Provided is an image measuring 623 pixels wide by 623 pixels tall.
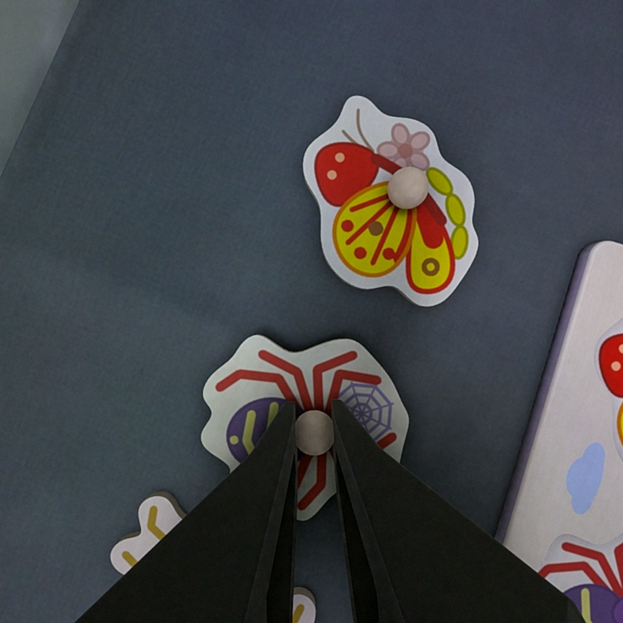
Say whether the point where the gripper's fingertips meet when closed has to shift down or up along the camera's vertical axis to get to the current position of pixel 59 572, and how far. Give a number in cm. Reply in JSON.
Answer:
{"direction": "down", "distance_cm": 5.6}

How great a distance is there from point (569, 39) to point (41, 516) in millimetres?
245

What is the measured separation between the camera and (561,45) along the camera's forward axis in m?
0.130

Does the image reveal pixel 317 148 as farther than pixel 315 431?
Yes

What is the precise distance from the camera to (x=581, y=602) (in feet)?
0.408

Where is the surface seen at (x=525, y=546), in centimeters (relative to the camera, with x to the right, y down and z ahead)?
(7.0, 7.6, 12.1)

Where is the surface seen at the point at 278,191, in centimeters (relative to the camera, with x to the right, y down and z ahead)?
(-1.1, -4.1, 12.8)

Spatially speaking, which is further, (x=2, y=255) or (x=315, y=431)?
(x=2, y=255)

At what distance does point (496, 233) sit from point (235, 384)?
10.2 centimetres

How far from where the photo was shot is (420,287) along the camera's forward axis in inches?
4.91

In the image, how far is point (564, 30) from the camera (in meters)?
0.130

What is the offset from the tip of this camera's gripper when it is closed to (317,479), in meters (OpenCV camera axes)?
(0.001, 0.020, 0.002)

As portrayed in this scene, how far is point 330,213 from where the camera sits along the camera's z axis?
124mm

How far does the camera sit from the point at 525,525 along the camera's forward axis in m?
0.121

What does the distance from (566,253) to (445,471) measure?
8.6 centimetres

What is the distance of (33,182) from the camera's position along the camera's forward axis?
126mm

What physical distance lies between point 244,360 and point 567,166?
0.129m

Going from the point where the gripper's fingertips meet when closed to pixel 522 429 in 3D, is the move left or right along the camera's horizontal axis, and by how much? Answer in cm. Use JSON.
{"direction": "right", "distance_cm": 7.2}

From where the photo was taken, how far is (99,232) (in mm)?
126

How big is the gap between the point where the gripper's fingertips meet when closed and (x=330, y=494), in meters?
0.026

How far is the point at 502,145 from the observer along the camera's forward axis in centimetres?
12.9

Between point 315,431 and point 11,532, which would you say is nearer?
point 315,431

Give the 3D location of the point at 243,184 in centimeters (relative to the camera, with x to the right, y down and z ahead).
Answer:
(-2.3, -4.4, 12.7)

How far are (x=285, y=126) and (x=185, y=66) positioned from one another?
0.040 m

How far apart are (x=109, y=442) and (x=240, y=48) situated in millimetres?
141
